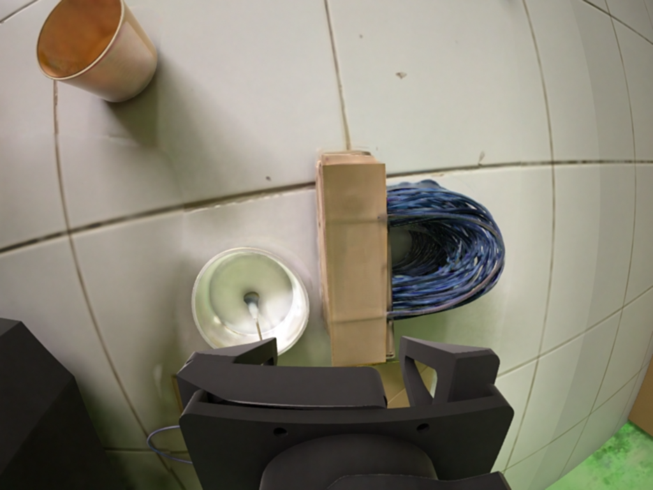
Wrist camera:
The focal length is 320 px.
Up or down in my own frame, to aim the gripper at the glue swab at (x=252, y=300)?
Down.
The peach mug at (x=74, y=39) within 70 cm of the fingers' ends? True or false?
True.
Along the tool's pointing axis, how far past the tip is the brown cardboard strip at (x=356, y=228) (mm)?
~59 mm.
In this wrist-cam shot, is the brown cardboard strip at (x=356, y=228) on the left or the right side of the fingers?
Right.
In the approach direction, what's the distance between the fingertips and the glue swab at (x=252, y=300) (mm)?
~113 mm.
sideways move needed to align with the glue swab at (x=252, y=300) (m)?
Left: 0.078 m.
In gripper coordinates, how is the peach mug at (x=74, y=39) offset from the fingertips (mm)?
Left: 233 mm; up: 242 mm; forward: 42 mm.
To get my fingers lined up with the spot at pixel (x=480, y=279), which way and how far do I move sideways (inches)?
Right: 5.2 in.
